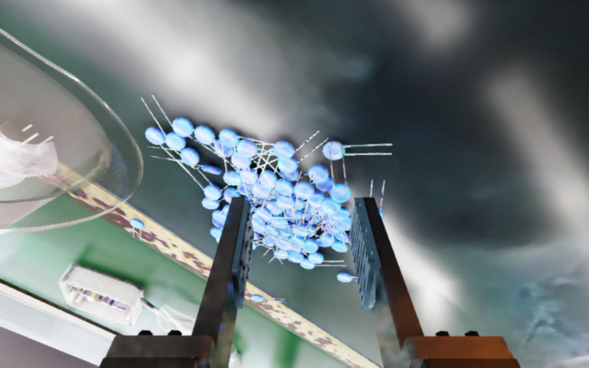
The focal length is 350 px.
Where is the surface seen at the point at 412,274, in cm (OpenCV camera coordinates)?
(9.6, 7.3, 28.4)

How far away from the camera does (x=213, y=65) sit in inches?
7.15

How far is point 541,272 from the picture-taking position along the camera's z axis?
0.25 m

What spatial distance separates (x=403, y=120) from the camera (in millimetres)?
181

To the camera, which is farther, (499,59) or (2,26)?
(2,26)

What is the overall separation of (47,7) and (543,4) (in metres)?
0.23

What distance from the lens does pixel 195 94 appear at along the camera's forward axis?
7.79 inches

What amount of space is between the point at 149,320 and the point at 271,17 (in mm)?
524

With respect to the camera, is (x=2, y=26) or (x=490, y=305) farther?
(x=490, y=305)

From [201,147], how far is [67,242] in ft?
0.89

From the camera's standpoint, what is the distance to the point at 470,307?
0.30 metres

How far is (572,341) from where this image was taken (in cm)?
30.8

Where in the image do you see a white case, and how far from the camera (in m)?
[97, 297], 0.456 m

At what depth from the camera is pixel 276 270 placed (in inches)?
12.89

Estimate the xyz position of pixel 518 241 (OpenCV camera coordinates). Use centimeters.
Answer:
(14.8, 3.8, 23.0)

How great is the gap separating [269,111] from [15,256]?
1.523ft

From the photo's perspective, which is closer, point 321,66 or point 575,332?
point 321,66

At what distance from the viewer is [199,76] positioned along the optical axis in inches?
7.41
